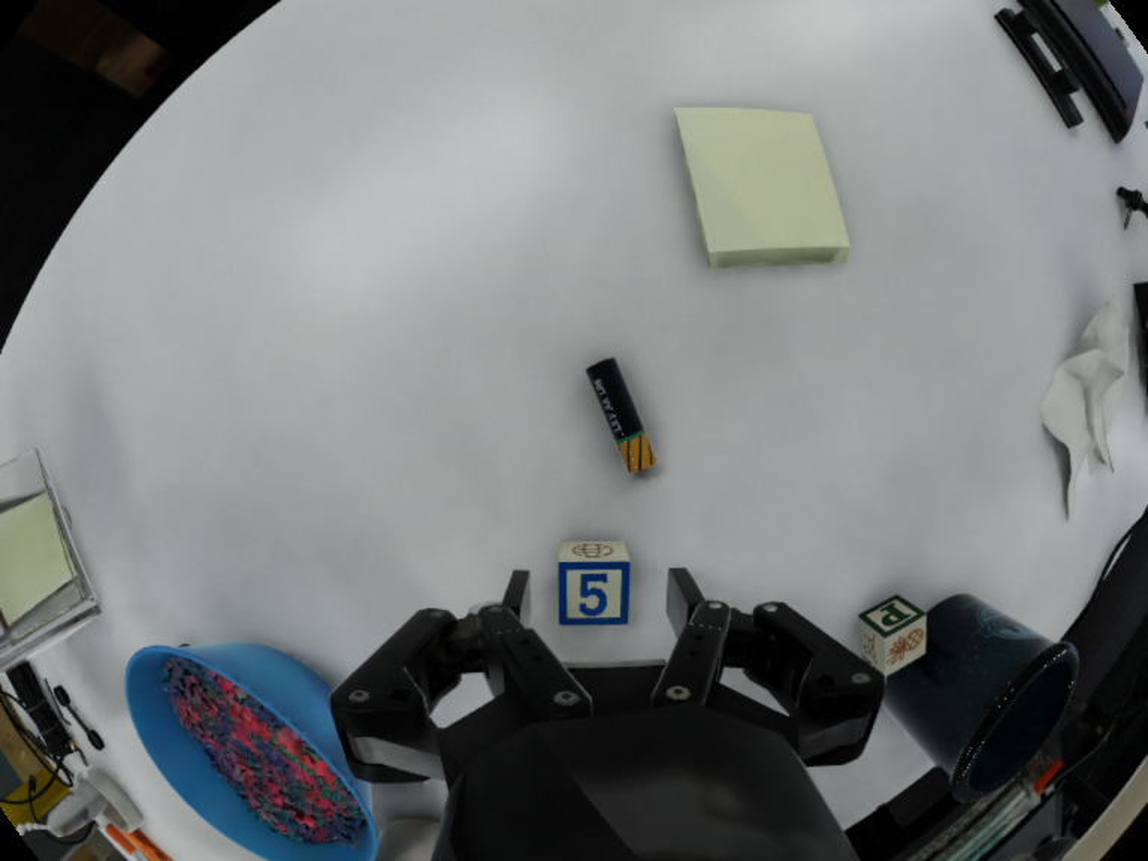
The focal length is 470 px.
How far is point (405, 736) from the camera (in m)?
0.091
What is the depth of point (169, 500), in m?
0.215
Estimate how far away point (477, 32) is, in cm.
19.4
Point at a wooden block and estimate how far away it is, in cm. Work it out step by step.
Position in the image: (601, 597)
Opposite edges: (559, 582), (629, 582)
Span in pixels = 629 - 559 = 70 px
Actual span: about 2.9 cm
Depth = focal length * actual span / span in pixels = 470 * 2.9 / 70 = 19.5 cm
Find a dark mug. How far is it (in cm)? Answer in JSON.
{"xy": [978, 676], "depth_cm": 15.6}
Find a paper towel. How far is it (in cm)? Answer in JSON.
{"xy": [1074, 426], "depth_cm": 20.2}
